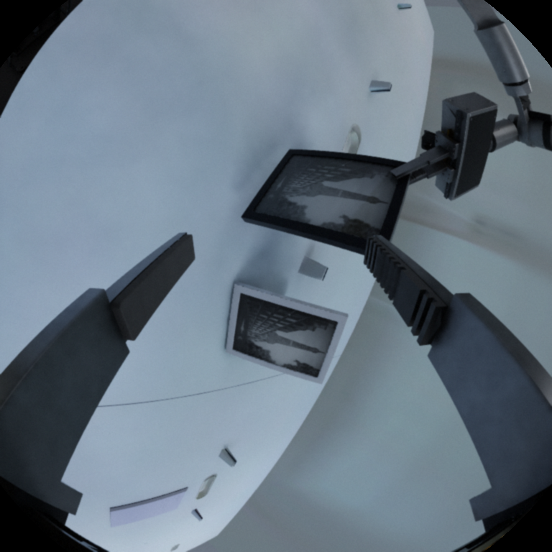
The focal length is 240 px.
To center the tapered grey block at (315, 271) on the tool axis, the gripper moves 79mm right and 192mm down.
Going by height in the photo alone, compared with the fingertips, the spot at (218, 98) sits higher.
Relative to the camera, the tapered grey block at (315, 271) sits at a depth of 519mm.
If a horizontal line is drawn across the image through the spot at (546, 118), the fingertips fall below it.
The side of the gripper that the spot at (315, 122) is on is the right.
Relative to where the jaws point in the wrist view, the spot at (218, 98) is 136mm up.
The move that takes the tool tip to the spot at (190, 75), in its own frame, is 115mm left, 166mm up and 214mm forward.
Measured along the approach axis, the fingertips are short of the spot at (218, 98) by 247mm.
